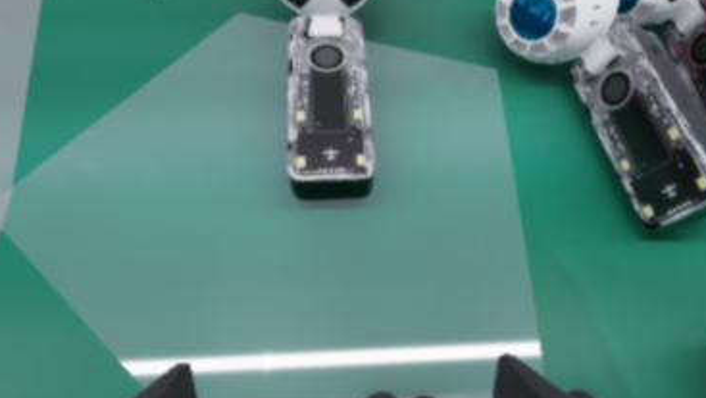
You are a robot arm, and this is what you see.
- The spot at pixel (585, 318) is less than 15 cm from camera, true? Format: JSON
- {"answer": false}
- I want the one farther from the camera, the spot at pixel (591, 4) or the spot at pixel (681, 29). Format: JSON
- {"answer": "spot at pixel (681, 29)"}
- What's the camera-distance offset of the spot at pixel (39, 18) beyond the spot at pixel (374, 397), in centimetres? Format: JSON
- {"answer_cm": 9.9}
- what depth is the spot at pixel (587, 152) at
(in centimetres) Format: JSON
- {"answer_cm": 25.3}
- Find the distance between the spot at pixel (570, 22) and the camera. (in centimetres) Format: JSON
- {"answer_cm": 23.7}
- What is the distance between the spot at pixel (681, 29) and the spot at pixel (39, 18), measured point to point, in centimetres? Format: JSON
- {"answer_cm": 39.8}
